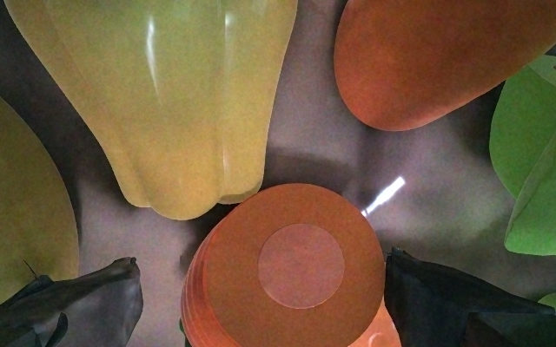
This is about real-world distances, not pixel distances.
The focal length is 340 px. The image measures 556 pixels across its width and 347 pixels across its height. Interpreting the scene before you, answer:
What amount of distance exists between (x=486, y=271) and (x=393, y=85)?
0.069 metres

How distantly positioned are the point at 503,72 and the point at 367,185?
0.134 ft

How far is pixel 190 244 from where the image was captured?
0.094 m

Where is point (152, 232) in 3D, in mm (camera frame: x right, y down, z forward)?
(-34, 16, 92)

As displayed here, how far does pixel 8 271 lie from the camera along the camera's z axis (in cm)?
6.5

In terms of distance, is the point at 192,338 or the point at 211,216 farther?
the point at 211,216

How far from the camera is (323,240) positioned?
71mm

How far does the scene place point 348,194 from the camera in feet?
0.285

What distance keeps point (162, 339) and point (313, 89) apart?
0.299 ft

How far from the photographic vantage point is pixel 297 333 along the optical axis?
2.44 inches

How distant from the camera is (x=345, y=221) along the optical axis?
0.075 m

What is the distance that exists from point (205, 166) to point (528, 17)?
0.053 m

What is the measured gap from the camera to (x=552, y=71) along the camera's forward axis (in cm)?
6.1

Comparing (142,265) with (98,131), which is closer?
(98,131)

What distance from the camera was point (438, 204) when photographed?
0.288 feet

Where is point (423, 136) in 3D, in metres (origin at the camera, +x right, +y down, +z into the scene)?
(0.034, -0.009, 0.080)

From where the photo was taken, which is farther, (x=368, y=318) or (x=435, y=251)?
(x=435, y=251)
